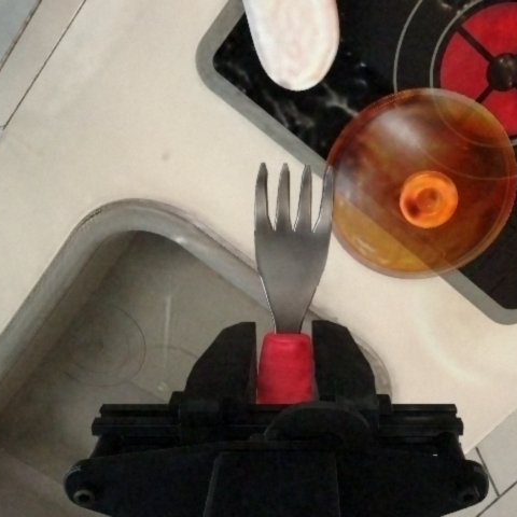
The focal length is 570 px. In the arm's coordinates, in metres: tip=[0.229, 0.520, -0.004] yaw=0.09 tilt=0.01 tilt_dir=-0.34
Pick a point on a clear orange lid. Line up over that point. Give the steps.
Clear orange lid: at (448, 198)
Spot straight below the gripper: (287, 274)
Gap right in the picture ≈ 0.066 m
Gap up in the picture ≈ 0.042 m
Picture right, in the arm's axes = (cos(yaw), sin(yaw)) = (cos(0.09), sin(0.09)) = (0.996, 0.090)
Picture up, in the arm's axes = (-sin(yaw), cos(yaw)) = (-0.090, 0.996)
Move = gap right × picture right + gap up × picture up = 0.066 × (0.996, 0.090) + 0.042 × (-0.090, 0.996) = (0.062, 0.048) m
Target = tip + move = (0.229, 0.520) + (0.062, 0.048) = (0.291, 0.568) m
Distance to move = √(0.062² + 0.048²) = 0.078 m
Lined up to begin with (within 0.02 m)? 0.078 ≥ 0.02, so no
